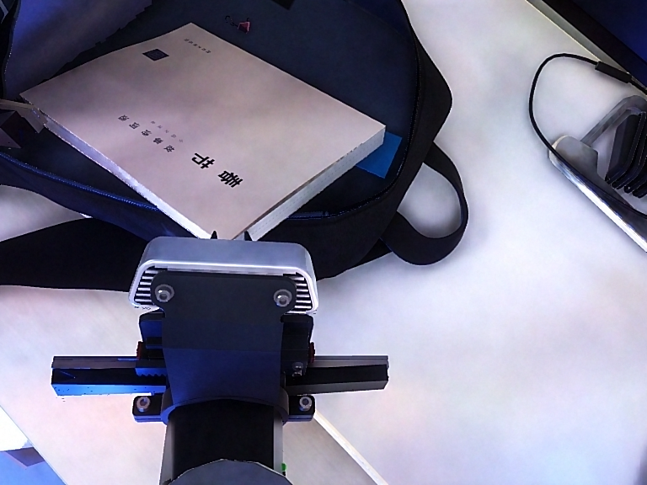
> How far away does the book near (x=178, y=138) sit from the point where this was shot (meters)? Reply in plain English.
Approximately 0.414 metres.
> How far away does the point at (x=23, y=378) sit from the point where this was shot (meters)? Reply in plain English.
Approximately 0.474 metres.
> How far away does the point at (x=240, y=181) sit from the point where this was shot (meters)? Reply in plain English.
Approximately 0.390 metres.
